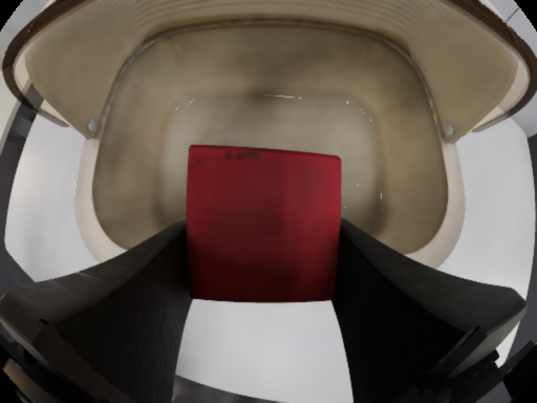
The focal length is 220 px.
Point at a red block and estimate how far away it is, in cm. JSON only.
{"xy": [269, 215], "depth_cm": 6.5}
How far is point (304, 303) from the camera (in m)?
0.26
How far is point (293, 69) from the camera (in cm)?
24.6
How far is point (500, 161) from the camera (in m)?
0.29
